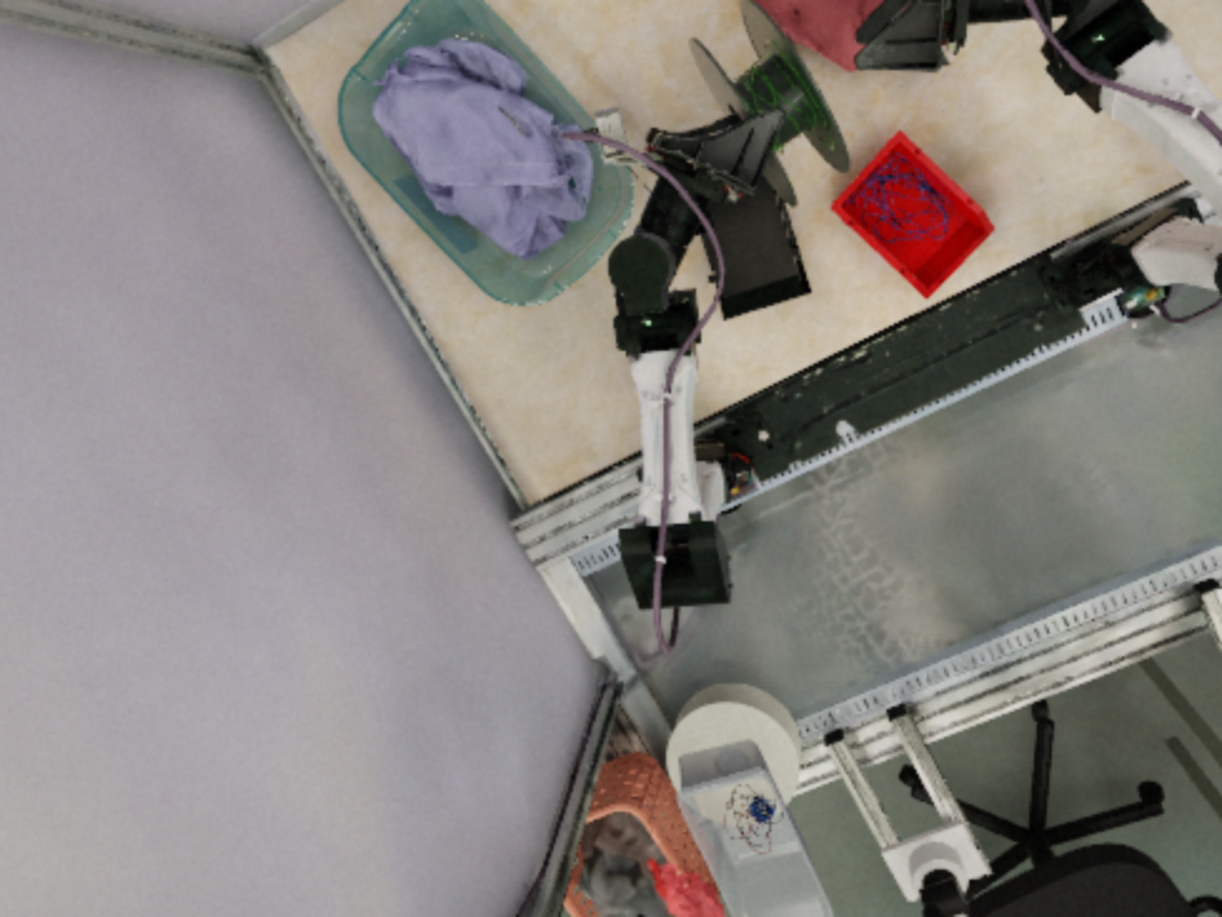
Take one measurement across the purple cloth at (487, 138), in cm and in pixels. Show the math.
True span ~ 18.5 cm
Edge pixels: (428, 196), (528, 100)
Span in the image = sqrt((528 - 428)**2 + (196 - 100)**2) = 139 px
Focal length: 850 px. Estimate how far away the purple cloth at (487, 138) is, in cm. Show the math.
Distance from the camera = focal length * true span / span in the image = 850 * 18.5 / 139 = 113.1 cm
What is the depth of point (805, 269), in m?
1.152
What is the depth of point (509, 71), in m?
1.078
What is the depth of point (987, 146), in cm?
109.2
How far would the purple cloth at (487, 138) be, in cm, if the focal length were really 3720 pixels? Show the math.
Distance from the camera = focal length * true span / span in the image = 3720 * 18.5 / 139 = 495.1 cm
